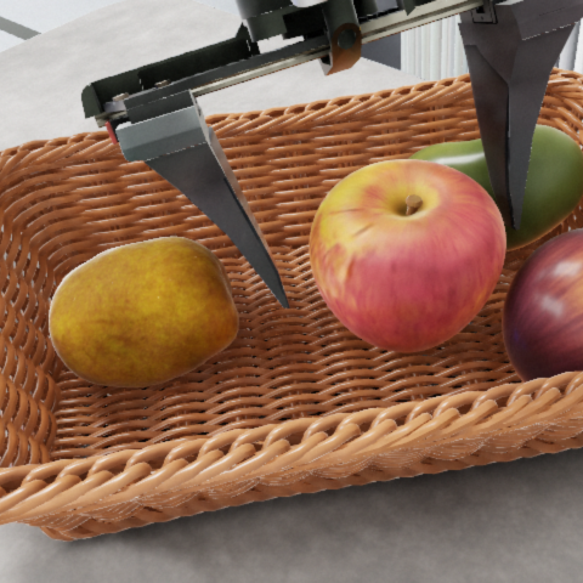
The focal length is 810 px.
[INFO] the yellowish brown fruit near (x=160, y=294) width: 3in.
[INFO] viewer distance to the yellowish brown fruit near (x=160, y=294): 12in.
